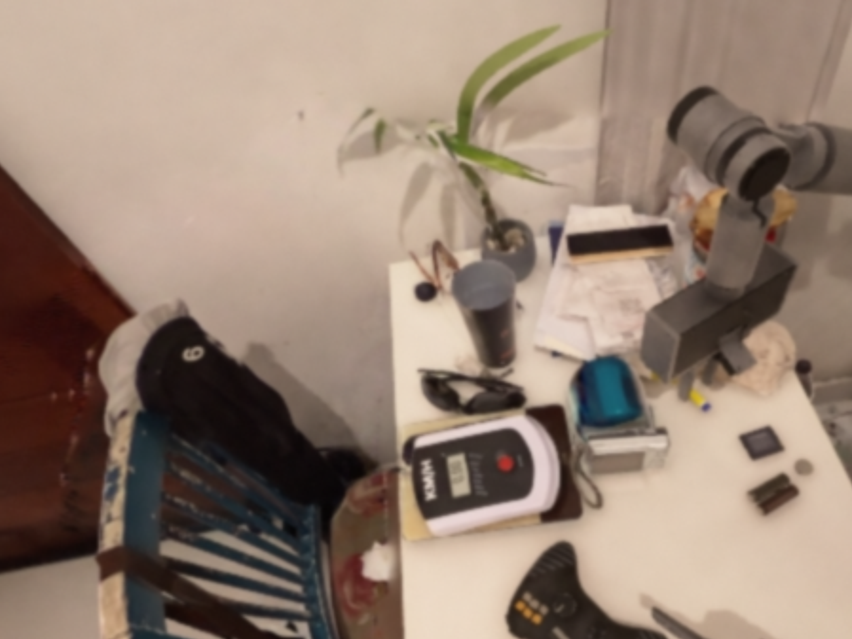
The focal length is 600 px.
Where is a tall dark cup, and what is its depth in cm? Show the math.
Position in the image: (477, 296)
Opposite edges: (465, 324), (516, 303)
Size in pixels = sqrt((516 - 465)^2 + (324 - 303)^2) = 55 px
Physical size: about 6.7 cm
Depth = focal length * physical size / size in pixels = 600 * 6.7 / 55 = 73.1 cm
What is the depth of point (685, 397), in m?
0.711
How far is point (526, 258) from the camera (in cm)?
83.7
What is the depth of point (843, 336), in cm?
136.8
